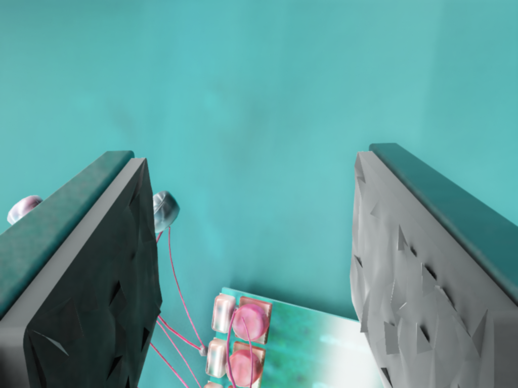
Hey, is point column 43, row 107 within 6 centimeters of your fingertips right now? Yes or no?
no
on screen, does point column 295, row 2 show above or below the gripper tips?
above
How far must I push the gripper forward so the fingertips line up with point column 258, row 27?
about 5.6 centimeters
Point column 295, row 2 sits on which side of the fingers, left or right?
right
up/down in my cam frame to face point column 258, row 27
up
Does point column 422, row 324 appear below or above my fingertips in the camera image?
below
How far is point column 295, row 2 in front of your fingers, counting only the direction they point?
about 5.4 centimeters
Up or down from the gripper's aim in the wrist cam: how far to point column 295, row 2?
up by 3.3 centimeters
